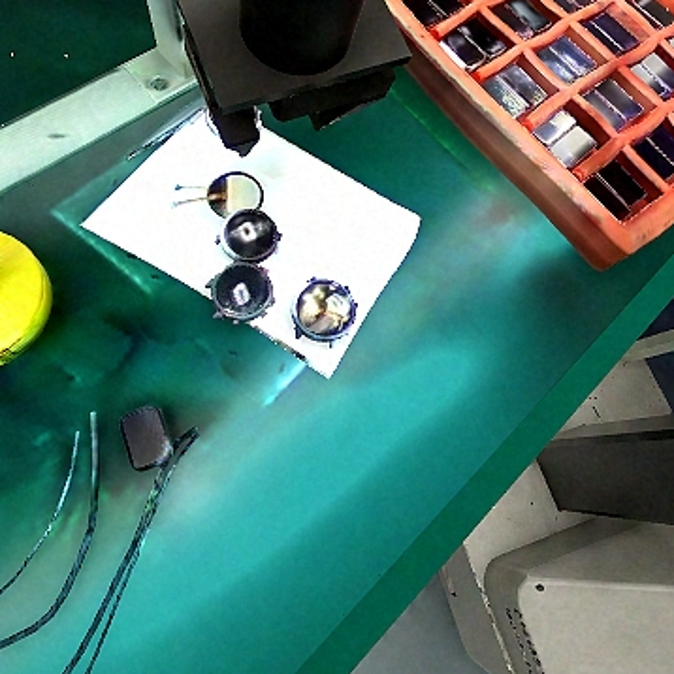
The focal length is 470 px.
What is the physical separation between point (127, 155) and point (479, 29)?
1.083 ft

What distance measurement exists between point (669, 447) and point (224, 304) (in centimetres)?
60.6

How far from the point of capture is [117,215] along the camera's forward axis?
32.8cm

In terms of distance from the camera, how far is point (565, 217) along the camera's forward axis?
389 millimetres

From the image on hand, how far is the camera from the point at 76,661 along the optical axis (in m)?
0.260

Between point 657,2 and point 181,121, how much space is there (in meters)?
0.484

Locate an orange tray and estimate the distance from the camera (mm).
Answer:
(497, 140), 386 mm

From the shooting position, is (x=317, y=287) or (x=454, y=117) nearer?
(x=317, y=287)

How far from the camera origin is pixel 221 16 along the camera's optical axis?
20.9cm

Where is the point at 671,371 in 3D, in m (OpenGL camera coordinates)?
(0.854, -0.071, -1.326)

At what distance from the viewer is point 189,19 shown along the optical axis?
20.5 cm

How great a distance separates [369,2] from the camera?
0.751ft

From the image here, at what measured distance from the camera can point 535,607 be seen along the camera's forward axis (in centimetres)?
73.5

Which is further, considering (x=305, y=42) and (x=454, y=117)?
(x=454, y=117)

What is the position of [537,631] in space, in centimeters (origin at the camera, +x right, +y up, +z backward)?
(27.2, -40.5, -73.2)

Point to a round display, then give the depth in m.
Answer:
(224, 198), 0.348 m

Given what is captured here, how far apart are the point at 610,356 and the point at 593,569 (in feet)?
1.623

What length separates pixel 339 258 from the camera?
35.5 cm
